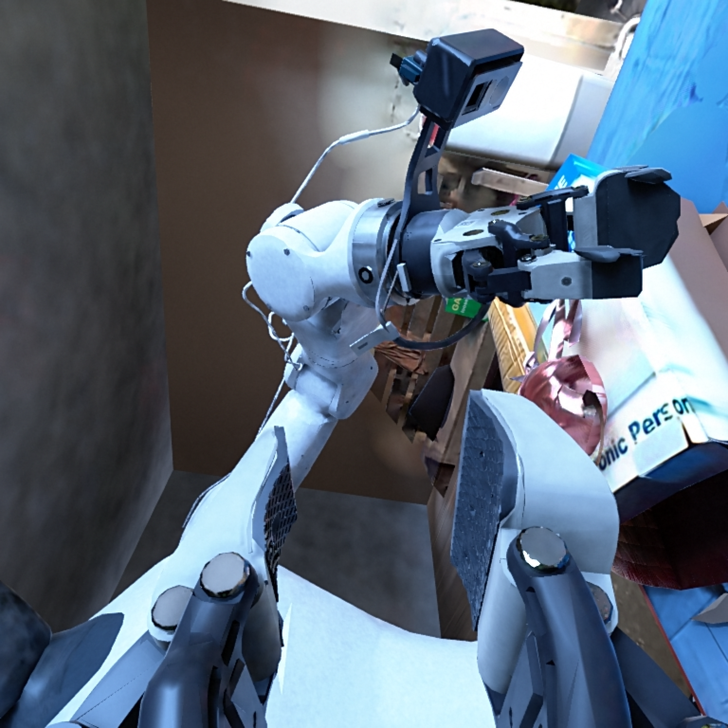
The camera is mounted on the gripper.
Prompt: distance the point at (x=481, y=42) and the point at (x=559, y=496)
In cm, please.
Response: 26.8 cm.

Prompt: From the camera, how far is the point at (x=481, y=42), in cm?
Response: 26.1 cm.

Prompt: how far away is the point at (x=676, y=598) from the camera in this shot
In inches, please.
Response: 16.6 in.

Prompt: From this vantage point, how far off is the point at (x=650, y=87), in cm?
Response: 58.5 cm.

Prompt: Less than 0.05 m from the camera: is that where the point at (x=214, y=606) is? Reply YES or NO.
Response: NO.

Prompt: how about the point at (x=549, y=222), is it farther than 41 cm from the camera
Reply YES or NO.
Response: NO.

